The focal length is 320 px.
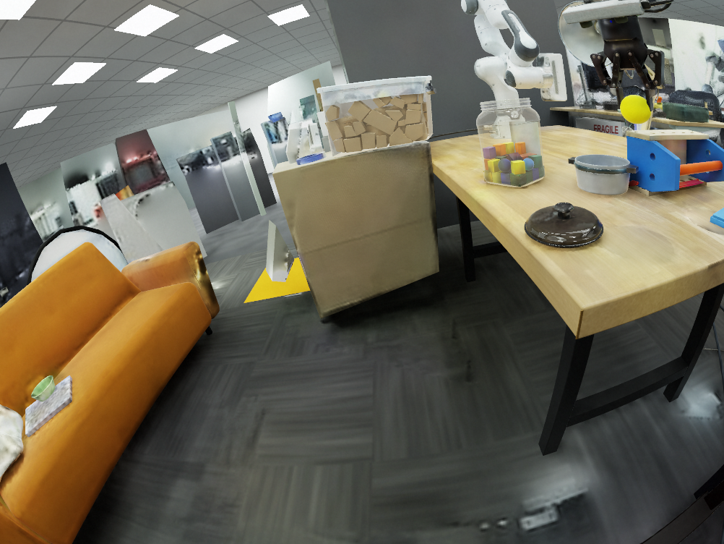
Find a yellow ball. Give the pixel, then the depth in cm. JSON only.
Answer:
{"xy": [636, 111], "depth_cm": 34.6}

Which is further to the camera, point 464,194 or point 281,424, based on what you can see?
point 281,424

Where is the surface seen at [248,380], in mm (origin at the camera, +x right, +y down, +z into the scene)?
(-545, 522, 1437)

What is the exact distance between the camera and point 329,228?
1.37 metres

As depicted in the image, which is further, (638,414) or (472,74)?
(472,74)

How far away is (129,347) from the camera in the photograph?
1175mm

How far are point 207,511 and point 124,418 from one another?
1.824ft

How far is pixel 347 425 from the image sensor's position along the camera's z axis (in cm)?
109.6

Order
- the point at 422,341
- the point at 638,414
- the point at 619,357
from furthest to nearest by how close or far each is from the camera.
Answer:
the point at 422,341
the point at 619,357
the point at 638,414

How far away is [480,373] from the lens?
1.16 meters

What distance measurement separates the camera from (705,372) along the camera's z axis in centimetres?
69.7

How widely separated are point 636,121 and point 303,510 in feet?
4.16

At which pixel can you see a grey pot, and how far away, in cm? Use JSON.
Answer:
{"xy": [615, 175], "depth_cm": 45.8}

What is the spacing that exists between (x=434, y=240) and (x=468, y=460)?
0.80m

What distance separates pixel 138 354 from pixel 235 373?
1.659 feet

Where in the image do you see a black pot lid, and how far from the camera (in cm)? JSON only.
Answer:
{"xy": [553, 229], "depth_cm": 38.4}

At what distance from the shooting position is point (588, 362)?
1012mm

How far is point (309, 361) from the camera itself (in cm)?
147.5

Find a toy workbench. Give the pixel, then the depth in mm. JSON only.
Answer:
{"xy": [657, 158], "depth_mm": 390}

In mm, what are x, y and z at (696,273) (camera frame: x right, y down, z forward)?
(412, 2, 244)

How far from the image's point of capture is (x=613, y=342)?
1042mm
